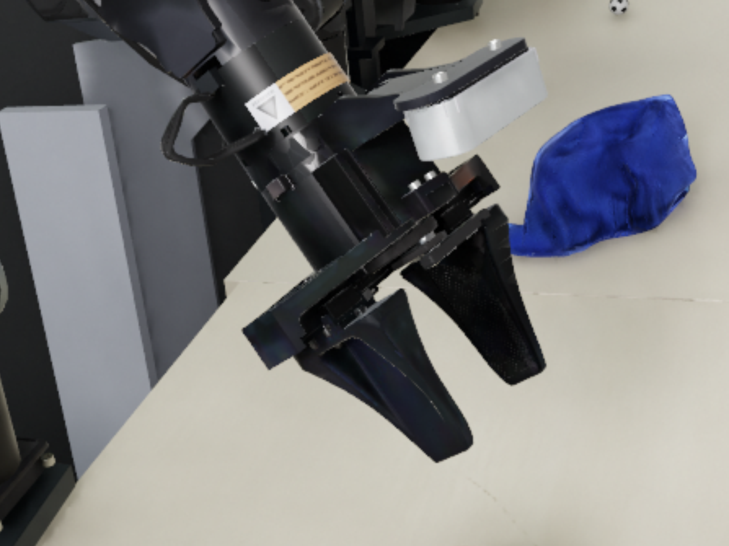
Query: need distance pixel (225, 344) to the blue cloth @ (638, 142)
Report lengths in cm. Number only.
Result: 41.3
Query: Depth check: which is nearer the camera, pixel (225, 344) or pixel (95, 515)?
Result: pixel (95, 515)
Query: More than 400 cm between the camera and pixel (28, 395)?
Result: no
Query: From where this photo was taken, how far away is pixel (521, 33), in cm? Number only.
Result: 173.8
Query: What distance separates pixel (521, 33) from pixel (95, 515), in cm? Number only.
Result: 107.8
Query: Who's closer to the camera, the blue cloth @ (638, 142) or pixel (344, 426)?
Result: pixel (344, 426)
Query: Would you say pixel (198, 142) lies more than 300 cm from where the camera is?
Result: no
